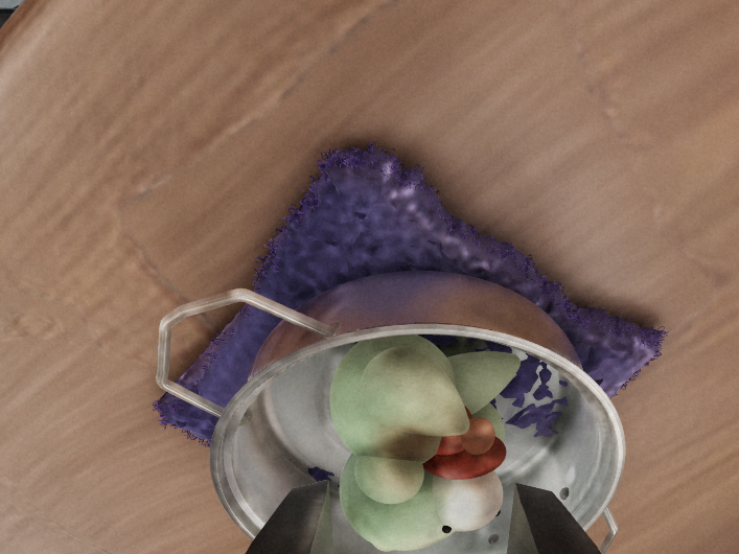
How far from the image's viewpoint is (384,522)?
0.164 meters

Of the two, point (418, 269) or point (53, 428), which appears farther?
point (53, 428)

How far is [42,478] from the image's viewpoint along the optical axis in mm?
236

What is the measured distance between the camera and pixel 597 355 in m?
0.176

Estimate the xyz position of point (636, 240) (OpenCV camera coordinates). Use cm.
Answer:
(7.1, -0.9, 17.0)

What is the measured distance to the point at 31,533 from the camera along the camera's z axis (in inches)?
10.24

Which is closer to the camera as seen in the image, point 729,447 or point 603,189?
point 603,189

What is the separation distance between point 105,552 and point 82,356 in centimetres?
11.6

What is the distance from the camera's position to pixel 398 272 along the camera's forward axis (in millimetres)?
159

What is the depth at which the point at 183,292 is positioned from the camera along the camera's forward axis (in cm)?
18.3

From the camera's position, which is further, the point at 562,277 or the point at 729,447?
the point at 729,447

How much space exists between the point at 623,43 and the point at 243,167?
95 millimetres

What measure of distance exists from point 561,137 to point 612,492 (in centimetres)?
9.1

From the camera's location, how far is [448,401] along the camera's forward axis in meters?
0.138

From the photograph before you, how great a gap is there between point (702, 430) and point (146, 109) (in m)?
0.200

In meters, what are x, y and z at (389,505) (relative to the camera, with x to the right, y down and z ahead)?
(0.005, 0.057, 0.162)

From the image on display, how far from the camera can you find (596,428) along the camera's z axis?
0.530ft
